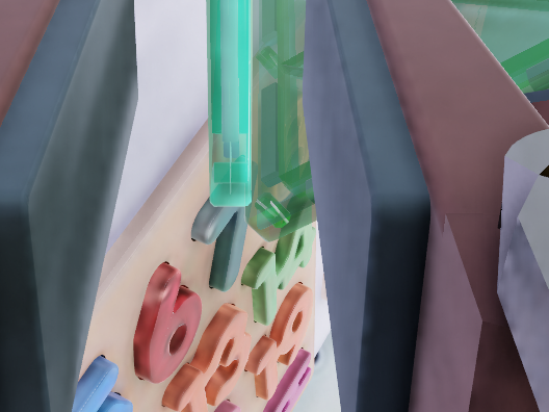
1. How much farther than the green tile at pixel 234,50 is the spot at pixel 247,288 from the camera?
Close to 8.3 in.
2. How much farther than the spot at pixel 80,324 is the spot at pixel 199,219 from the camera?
Close to 8.5 in.
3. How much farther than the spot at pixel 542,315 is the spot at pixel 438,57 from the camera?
Close to 1.3 in.
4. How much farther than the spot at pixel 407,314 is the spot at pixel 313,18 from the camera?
Close to 1.6 in.
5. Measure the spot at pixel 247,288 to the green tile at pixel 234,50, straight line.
Just about 8.5 in.
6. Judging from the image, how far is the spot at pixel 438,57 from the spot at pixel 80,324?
~1.2 in
